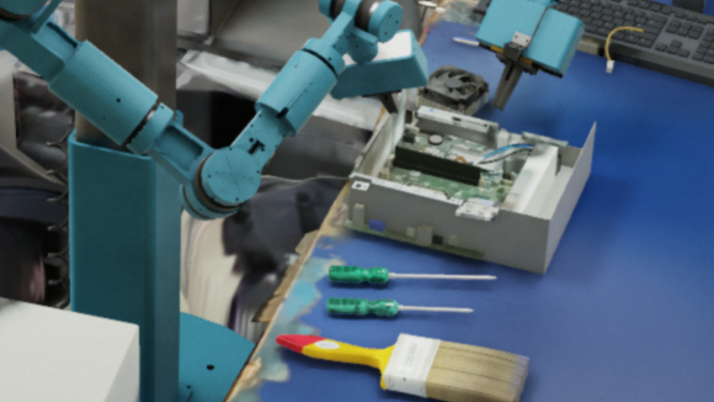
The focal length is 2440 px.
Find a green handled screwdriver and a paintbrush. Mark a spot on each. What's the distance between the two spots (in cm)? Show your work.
Green handled screwdriver: pixel (341, 276), depth ~ 340.0 cm
Paintbrush: pixel (451, 364), depth ~ 321.7 cm
Difference across the image ~ 16.4 cm
Depth difference = 340.0 - 321.7 = 18.3 cm
Total distance = sqrt(difference across the image**2 + depth difference**2) = sqrt(16.4**2 + 18.3**2) = 24.6 cm
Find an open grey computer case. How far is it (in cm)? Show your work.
Pixel: (438, 210)
Edges: (362, 151), (577, 200)
Apparent span = sqrt((577 - 362)**2 + (200 - 151)**2) = 221 px
Physical span ~ 31.8 cm
Distance from the camera = focal length * physical span / apparent span = 2440 * 31.8 / 221 = 351.1 cm
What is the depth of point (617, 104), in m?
3.827
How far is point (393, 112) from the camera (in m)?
3.532
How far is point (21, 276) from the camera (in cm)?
448.0
